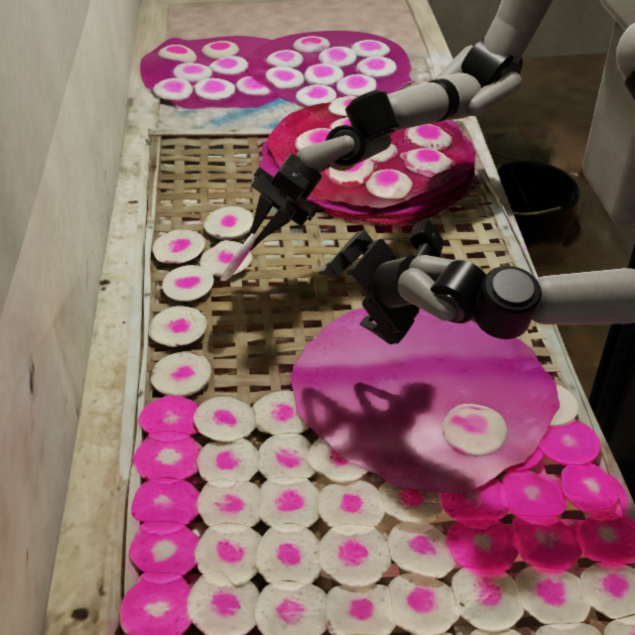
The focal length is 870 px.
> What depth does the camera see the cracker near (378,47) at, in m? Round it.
1.9 m
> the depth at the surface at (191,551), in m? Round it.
1.0 m
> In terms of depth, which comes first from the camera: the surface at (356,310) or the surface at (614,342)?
the surface at (356,310)
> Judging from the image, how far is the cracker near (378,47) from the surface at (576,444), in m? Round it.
1.2 m
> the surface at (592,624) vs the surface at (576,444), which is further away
the surface at (576,444)
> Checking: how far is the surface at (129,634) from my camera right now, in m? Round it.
0.9 m
